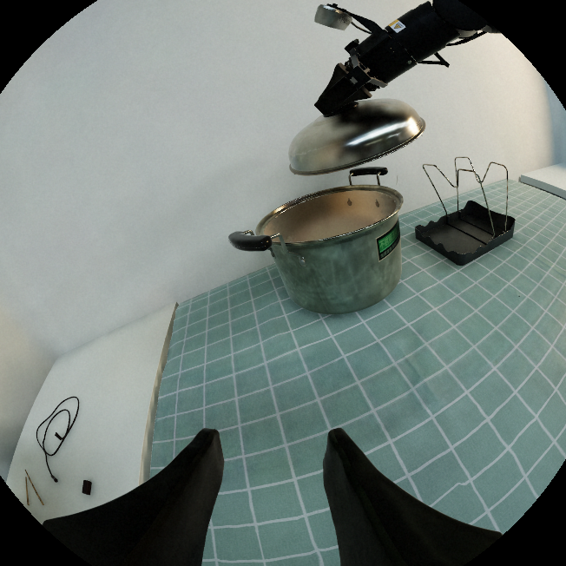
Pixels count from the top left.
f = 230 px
<question>Is the black rack at [485, 232] or is the silver pot lid at [380, 122] the farther one from the camera?
(a) the silver pot lid (b) the black rack</question>
<answer>(b)</answer>
<question>What's the camera-distance offset of point [101, 365] beyond point [173, 407]?
(a) 13.6 centimetres (b) 3.5 centimetres (c) 6.9 centimetres</question>
<answer>(a)</answer>
<question>How far is point [253, 463] from me, looking through this camera?
(a) 37.2 centimetres (b) 18.4 centimetres (c) 26.1 centimetres (d) 53.0 centimetres</question>
<answer>(b)</answer>
